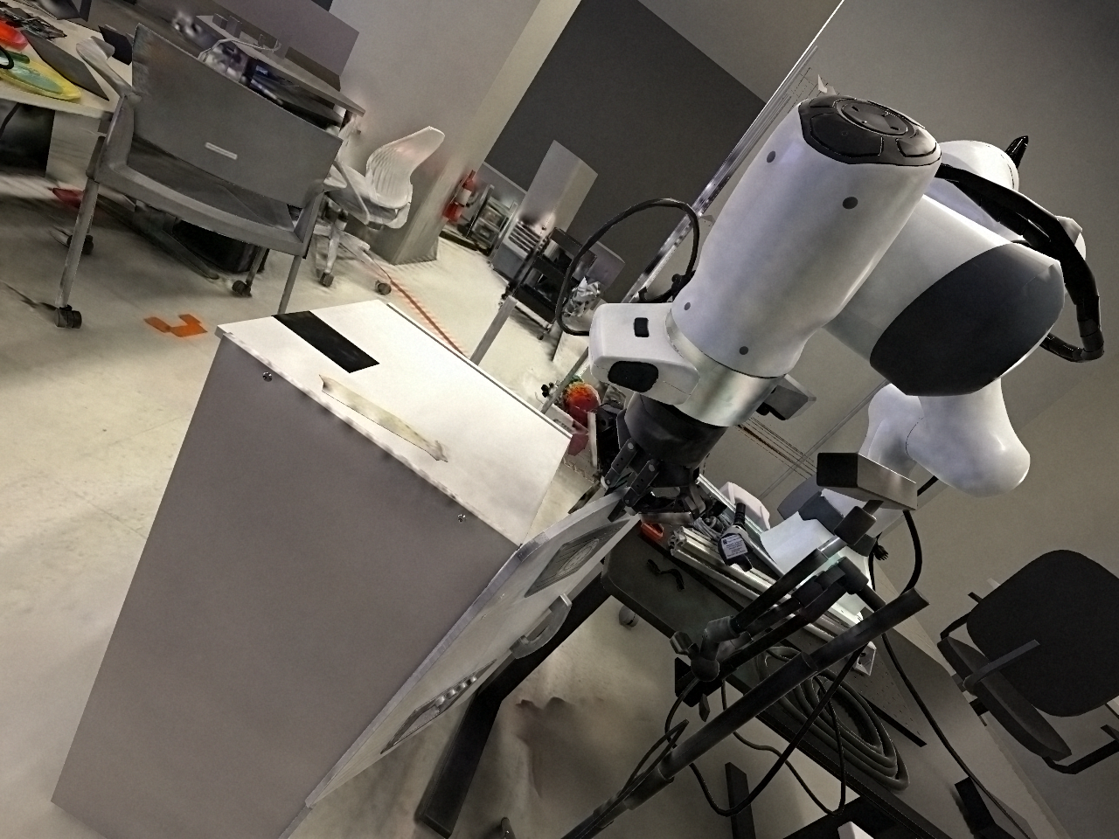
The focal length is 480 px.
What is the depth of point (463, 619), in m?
0.422
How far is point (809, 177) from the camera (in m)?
0.222
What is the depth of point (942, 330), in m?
0.268
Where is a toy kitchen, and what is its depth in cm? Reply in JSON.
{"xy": [407, 512], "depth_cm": 40.1}
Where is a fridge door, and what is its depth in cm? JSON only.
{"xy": [520, 581], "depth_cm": 43.1}
